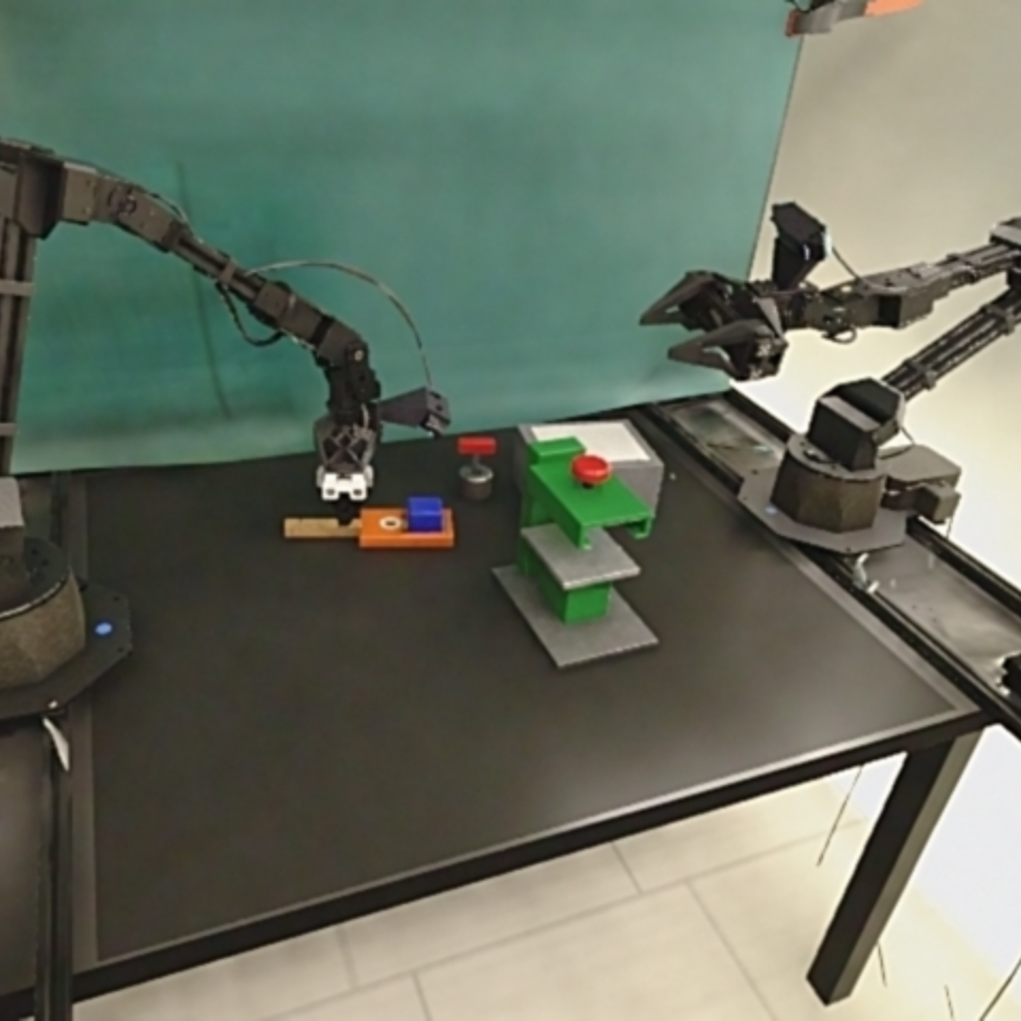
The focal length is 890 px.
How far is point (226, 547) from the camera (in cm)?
104.2
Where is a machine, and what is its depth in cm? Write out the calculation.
Position in the image: (558, 475)
Edge pixels: (568, 436), (576, 665)
Size in pixels = √((576 − 568)² + (665 − 436)²) = 229 px
Actual size ≈ 24.4 cm
Depth = focal length × actual size ÷ size in pixels = 890 × 24.4 ÷ 229 = 94.8 cm
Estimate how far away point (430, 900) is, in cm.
148.3
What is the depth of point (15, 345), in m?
0.693
